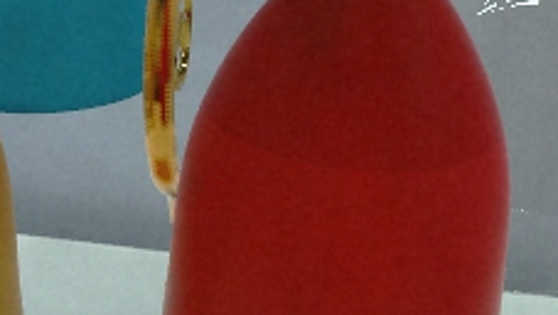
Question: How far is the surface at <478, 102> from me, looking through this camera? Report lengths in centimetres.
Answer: 38.6 centimeters

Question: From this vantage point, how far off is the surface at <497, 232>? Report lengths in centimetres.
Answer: 39.5 centimeters

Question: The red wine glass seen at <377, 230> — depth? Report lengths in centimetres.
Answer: 37.4 centimeters

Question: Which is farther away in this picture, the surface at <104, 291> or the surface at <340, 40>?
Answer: the surface at <104, 291>

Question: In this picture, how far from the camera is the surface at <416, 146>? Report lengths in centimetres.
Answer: 37.4 centimeters

